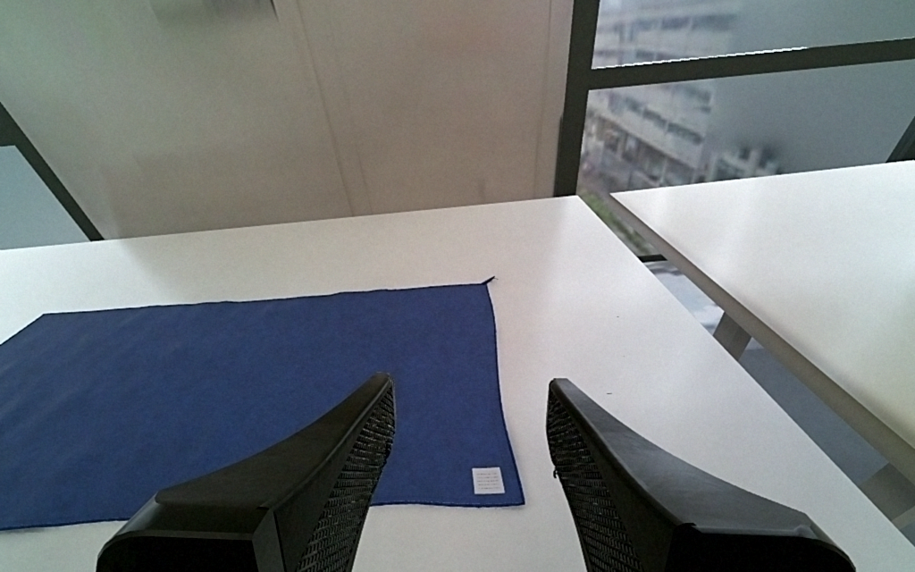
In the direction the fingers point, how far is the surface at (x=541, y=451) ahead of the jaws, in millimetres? 133 mm.
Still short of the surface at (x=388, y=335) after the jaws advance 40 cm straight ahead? No.
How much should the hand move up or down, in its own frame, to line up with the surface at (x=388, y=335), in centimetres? Down by 9.8 cm.
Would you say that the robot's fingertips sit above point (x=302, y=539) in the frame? Yes.
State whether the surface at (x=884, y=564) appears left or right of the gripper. Right.
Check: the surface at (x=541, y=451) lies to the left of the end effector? No.
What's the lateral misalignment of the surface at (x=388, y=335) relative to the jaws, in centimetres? Left by 9.7 cm.
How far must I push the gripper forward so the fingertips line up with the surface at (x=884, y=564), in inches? 2.4 in.
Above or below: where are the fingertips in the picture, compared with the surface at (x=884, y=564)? Above.
